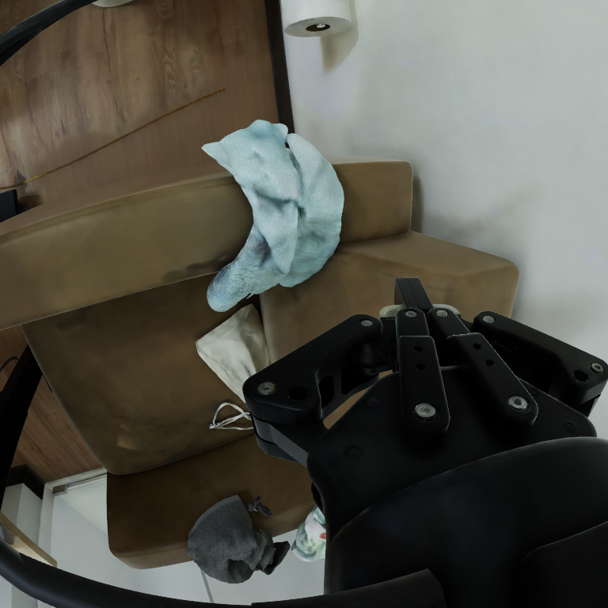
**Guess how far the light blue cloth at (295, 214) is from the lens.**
around 0.307 meters

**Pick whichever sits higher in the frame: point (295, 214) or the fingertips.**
point (295, 214)

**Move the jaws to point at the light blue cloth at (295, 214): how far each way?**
left by 0.079 meters, up by 0.009 meters

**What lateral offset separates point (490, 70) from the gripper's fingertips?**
right by 0.138 meters

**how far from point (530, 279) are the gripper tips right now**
around 0.271 meters

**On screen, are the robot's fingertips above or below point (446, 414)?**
above

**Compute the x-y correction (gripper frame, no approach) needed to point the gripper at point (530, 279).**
right by 0.195 meters, down by 0.065 meters

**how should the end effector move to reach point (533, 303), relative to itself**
right by 0.203 meters, down by 0.093 meters, forward by 0.168 meters

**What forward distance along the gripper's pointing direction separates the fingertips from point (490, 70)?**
around 0.227 meters

